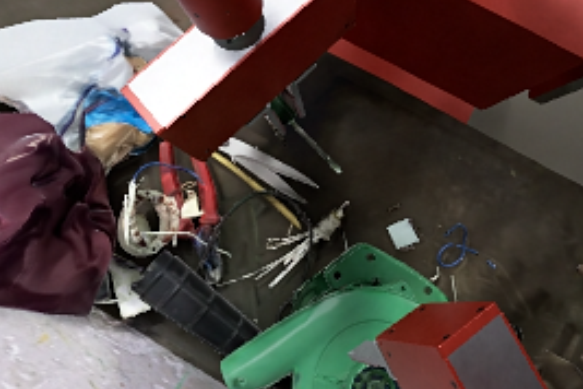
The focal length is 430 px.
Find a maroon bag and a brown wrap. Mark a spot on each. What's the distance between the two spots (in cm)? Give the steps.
Maroon bag: at (68, 215), depth ≈ 47.0 cm
Brown wrap: at (105, 138), depth ≈ 53.0 cm
Difference in the image plane ≈ 8.5 cm
Depth difference = 53.0 - 47.0 = 6.0 cm
Total distance = √(difference in the image plane² + depth difference²) = √(8.5² + 6.0²) = 10.4 cm
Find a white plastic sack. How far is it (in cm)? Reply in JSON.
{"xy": [66, 62], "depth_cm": 51.9}
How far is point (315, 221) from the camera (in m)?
0.59
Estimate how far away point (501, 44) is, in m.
0.45
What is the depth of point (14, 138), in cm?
47.7
